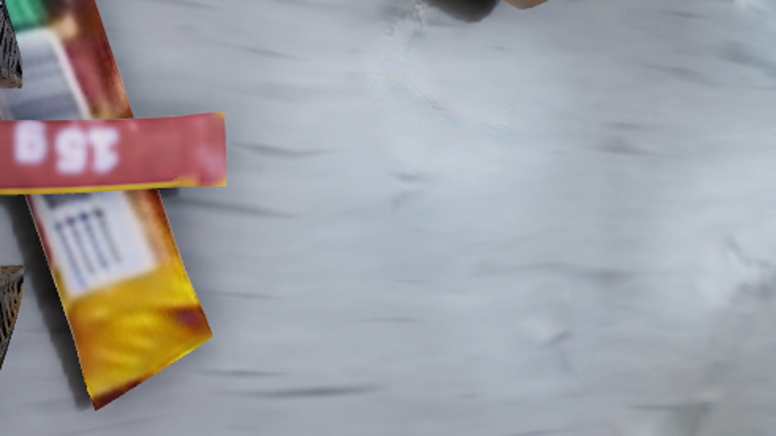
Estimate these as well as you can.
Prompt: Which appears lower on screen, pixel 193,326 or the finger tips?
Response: Pixel 193,326

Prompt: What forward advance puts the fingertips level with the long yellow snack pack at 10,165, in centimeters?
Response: 2.2 cm

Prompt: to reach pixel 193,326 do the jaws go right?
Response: Yes

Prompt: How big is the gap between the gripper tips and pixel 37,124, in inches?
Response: 1.1 in

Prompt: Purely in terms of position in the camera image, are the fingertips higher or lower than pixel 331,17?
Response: Lower

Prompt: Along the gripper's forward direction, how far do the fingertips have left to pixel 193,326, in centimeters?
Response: 5.8 cm

